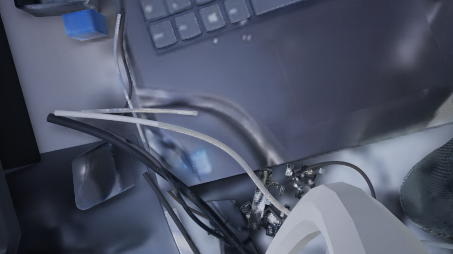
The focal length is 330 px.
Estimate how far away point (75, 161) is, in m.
0.228
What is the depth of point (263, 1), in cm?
23.9
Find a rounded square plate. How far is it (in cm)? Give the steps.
Pixel: (99, 176)
Edges: (88, 150), (112, 197)
Apparent span = sqrt((112 - 88)**2 + (197 - 150)**2) = 53 px
Real span ~ 3.6 cm
Distance from the camera = focal length * real span / apparent span = 330 * 3.6 / 53 = 22.4 cm
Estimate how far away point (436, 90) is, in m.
0.241
